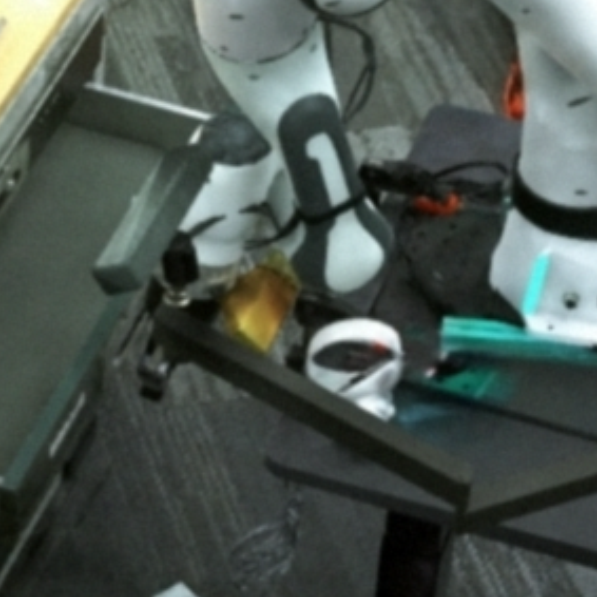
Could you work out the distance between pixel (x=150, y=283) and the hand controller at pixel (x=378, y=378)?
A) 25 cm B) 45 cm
A) 25 cm
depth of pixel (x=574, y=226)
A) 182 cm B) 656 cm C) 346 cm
C) 346 cm
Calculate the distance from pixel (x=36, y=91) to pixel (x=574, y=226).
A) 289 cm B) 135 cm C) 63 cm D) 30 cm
C) 63 cm
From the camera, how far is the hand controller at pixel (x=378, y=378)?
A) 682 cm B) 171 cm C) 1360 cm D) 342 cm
D) 342 cm
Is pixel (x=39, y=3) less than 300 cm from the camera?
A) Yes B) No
B) No
